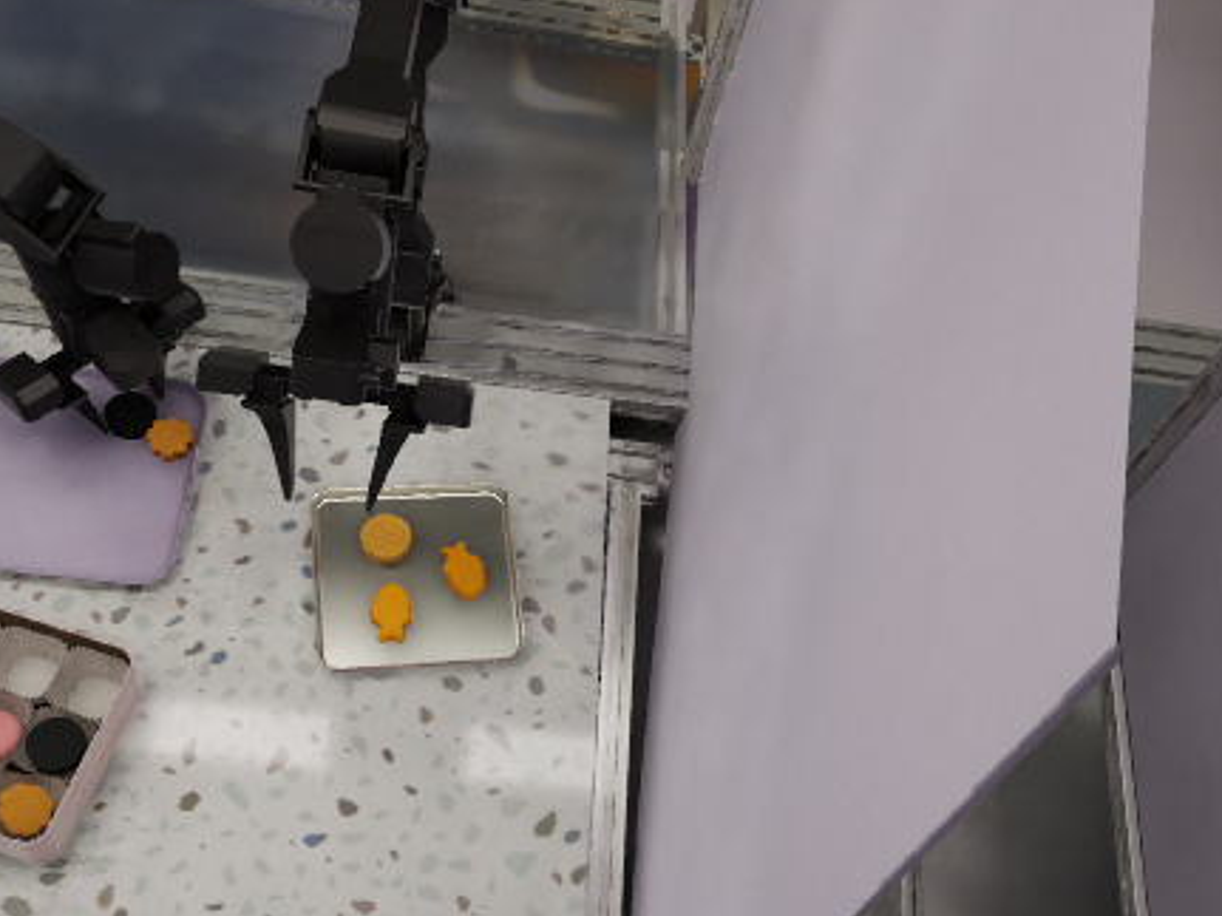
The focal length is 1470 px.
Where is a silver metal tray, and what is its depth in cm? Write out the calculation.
Position in the image: (472, 506)
Endpoints: (315, 581), (515, 570)
Span in the image = √((515 - 315)² + (581 - 570)²) = 200 px
Actual span ≈ 18.2 cm
Depth = focal length · actual span / span in the image = 1470 · 18.2 / 200 = 133.8 cm
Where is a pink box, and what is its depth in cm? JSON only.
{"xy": [66, 812], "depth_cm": 116.9}
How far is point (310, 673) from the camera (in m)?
1.30
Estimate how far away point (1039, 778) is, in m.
2.44
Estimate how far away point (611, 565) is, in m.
1.41
